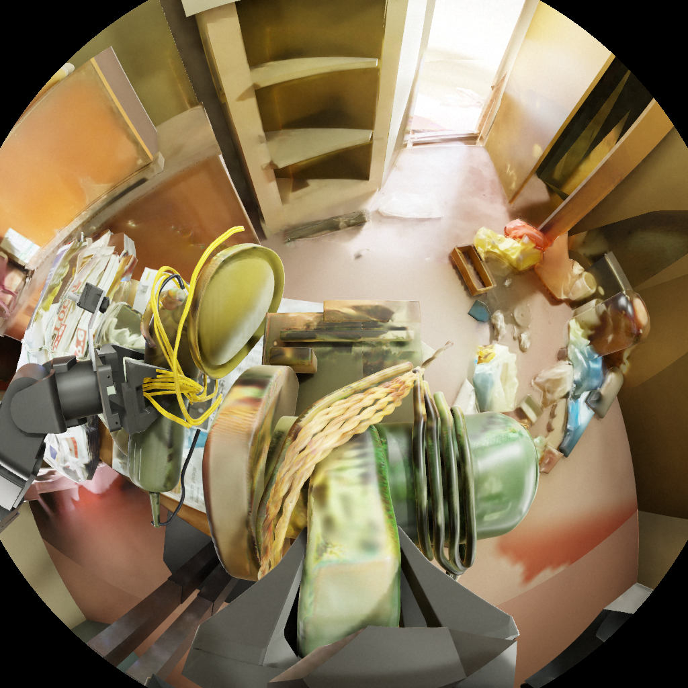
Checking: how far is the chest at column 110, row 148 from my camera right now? 33.9 cm from the camera.
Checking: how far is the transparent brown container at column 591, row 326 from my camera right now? 97.8 cm from the camera.
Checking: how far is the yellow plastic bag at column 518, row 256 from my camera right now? 122.5 cm from the camera.
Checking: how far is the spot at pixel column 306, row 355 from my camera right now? 24.5 cm from the camera.
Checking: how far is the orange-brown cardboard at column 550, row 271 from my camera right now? 120.6 cm from the camera.
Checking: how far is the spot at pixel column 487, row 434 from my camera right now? 15.8 cm from the camera.
